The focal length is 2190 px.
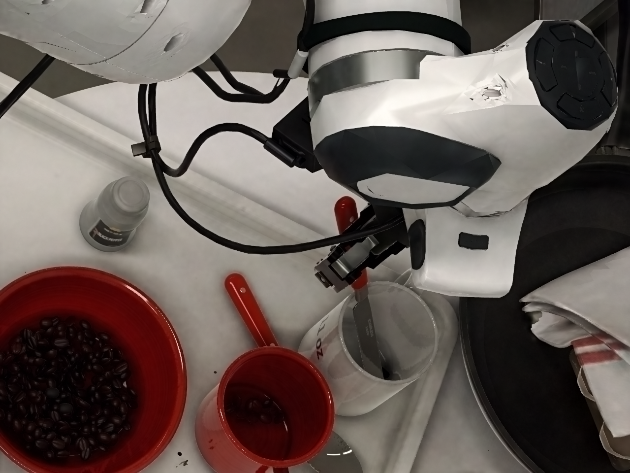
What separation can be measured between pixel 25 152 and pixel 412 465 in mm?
388

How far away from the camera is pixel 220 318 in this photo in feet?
5.58

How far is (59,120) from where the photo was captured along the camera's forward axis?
168.8 cm

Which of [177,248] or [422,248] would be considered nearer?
[422,248]

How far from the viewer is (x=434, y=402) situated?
171.2 cm

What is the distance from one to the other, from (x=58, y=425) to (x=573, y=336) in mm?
426

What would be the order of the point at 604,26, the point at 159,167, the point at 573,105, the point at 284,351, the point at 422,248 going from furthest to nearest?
the point at 604,26 > the point at 284,351 > the point at 159,167 > the point at 422,248 > the point at 573,105

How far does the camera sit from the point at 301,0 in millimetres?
2684

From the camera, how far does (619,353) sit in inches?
67.57

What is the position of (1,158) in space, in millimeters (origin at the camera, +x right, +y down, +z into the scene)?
(-240, -60, 1681)

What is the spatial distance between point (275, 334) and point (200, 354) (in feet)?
0.21

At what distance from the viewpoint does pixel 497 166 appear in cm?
131.5

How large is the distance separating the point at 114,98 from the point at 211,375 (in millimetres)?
236

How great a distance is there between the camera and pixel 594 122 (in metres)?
1.29

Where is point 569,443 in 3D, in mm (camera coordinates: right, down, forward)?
(206, 167, 1771)

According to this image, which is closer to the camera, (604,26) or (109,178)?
(109,178)

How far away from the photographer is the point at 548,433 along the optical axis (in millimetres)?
1767
